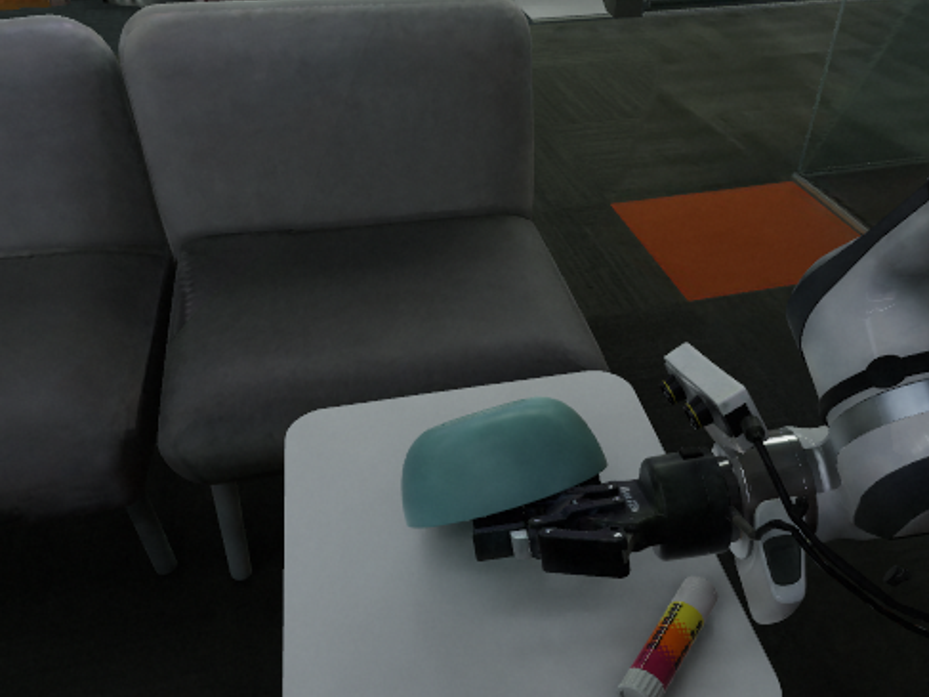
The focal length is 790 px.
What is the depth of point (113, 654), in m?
1.297
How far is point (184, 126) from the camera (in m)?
1.344
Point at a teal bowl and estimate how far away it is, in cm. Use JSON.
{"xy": [491, 445], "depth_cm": 56.7}
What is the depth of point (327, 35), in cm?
128.2
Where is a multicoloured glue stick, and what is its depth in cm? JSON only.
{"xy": [683, 629], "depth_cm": 58.3}
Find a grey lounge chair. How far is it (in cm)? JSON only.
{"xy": [321, 275], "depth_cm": 133.6}
